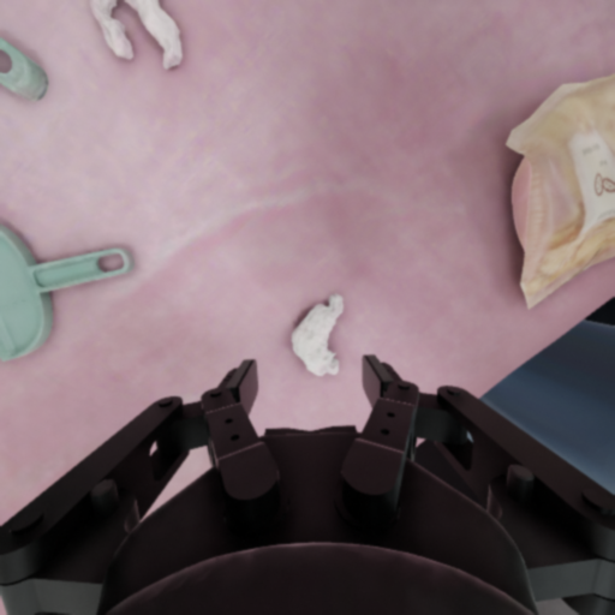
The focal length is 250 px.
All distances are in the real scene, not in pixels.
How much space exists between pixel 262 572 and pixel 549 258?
0.839 feet

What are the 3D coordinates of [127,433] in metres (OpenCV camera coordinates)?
(-0.061, 0.042, 0.085)

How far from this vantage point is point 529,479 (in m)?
0.062

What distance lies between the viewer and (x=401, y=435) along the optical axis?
7.1 centimetres

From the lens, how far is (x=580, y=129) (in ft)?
0.550

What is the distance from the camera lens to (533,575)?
51 mm

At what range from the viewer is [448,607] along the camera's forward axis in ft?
0.075

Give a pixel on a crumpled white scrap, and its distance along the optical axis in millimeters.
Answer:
(322, 323), 211 millimeters

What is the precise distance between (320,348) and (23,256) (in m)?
0.254

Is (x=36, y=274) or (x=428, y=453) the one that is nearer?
(x=36, y=274)

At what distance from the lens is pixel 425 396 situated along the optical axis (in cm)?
10.8

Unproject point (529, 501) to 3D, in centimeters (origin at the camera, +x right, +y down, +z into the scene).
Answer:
(5.5, 4.8, 6.3)

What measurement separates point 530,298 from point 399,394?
7.50 inches

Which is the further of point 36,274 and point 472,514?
point 36,274

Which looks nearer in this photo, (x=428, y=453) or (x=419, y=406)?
(x=419, y=406)

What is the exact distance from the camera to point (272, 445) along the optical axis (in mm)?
78

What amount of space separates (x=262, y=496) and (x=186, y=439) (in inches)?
2.54

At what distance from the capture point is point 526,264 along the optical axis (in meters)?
0.196
